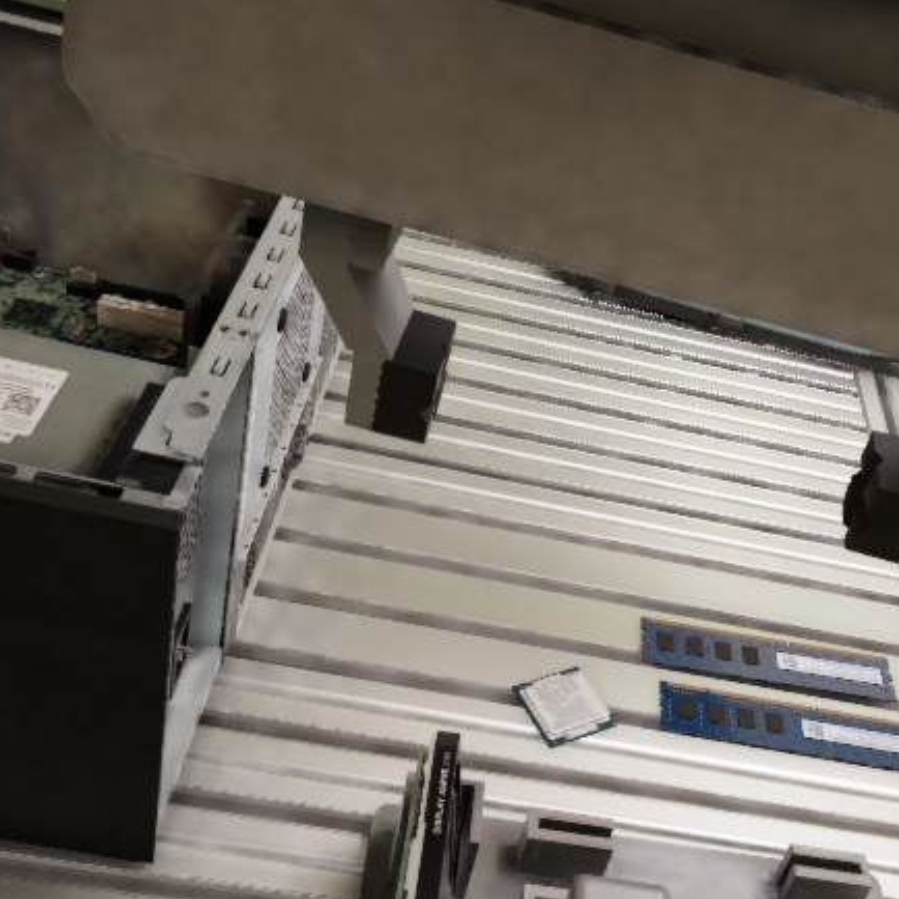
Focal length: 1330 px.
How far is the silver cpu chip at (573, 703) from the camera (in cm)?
65.6
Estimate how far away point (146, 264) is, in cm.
76.3
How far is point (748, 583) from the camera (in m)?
0.721
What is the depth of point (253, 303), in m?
0.507
